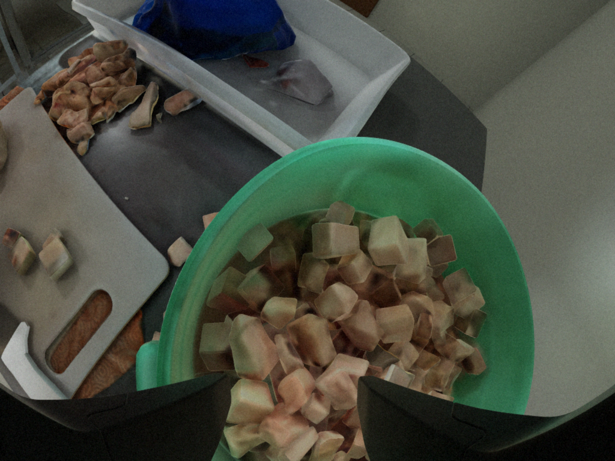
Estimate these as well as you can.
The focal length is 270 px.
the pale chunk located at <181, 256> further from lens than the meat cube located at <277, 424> yes
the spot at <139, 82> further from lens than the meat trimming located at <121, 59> yes
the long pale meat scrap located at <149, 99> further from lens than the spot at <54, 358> yes
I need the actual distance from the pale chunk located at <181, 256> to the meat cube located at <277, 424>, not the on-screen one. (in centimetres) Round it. 17 centimetres
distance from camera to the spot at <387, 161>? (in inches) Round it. 7 inches
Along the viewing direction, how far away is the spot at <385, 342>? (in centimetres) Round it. 18 centimetres
